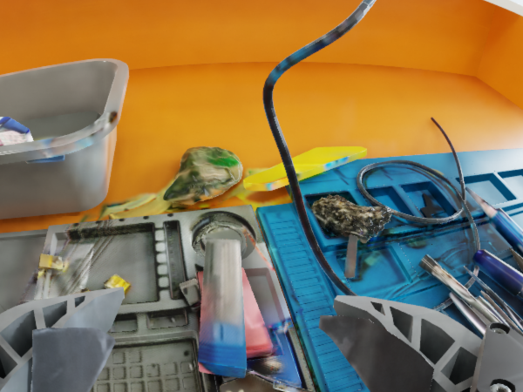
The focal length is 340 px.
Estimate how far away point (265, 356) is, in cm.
14.7
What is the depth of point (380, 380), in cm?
7.4
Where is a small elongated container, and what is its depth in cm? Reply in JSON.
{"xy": [228, 352], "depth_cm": 12.8}
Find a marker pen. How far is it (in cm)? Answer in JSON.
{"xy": [514, 287], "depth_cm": 15.4}
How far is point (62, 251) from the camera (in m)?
0.192
